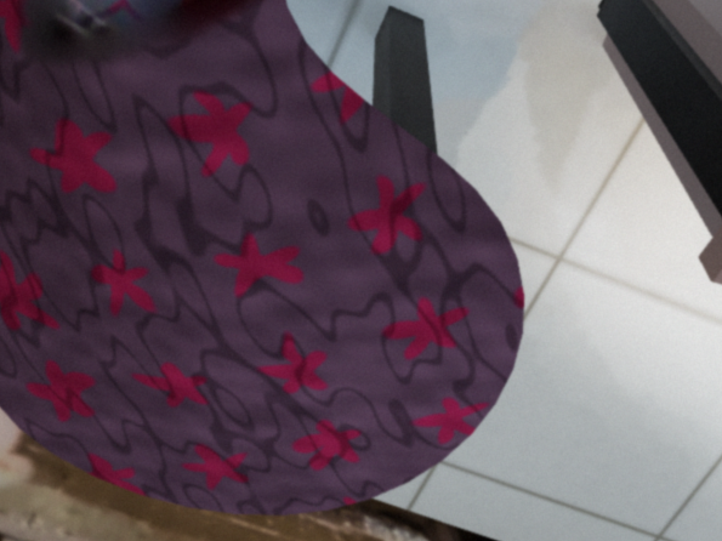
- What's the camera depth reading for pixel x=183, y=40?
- 19.5 inches
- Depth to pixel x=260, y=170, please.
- 20.9 inches
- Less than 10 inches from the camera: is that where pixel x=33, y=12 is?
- No
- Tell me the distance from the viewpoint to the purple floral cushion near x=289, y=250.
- 21.6 inches
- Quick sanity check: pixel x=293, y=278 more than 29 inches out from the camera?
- No
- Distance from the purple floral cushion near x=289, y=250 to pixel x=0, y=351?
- 8.0 inches
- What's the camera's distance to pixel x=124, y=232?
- 21.4 inches
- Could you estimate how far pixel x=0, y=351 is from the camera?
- 24.3 inches
